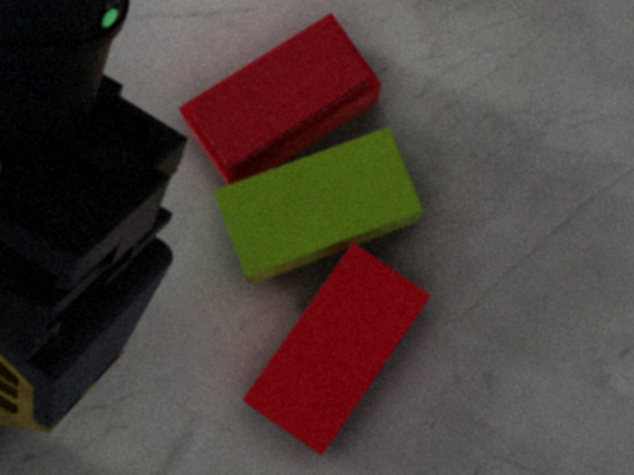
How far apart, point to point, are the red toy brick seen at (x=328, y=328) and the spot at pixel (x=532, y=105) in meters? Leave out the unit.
0.117

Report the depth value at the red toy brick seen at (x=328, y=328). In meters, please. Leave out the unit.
0.347

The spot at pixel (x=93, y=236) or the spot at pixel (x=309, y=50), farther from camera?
spot at pixel (x=309, y=50)

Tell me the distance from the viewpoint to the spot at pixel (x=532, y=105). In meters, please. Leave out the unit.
0.386

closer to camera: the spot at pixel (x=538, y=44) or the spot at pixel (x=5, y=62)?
spot at pixel (x=5, y=62)

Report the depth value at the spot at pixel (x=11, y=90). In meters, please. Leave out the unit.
0.224

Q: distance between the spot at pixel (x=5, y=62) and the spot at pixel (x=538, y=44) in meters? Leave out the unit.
0.229

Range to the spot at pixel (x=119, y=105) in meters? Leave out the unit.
0.269

